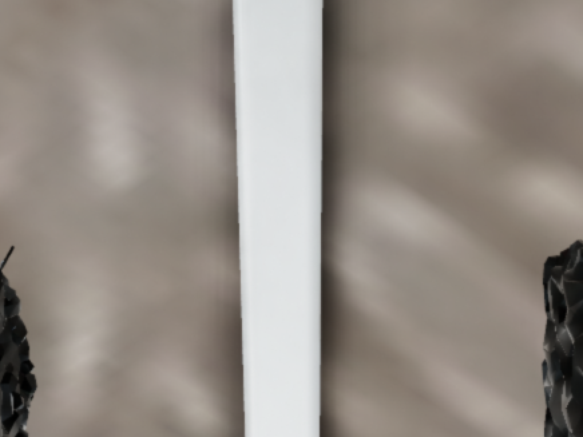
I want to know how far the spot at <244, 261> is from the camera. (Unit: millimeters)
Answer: Estimated at 128 millimeters.
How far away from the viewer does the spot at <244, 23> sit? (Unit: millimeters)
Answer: Roughly 116 millimeters from the viewpoint.
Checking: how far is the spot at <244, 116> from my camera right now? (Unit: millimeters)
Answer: 120 millimeters.
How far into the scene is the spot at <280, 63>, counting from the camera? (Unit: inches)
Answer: I'd estimate 4.6 inches.
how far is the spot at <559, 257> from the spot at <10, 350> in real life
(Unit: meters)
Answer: 0.046 meters
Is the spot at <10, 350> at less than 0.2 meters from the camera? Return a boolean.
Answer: true
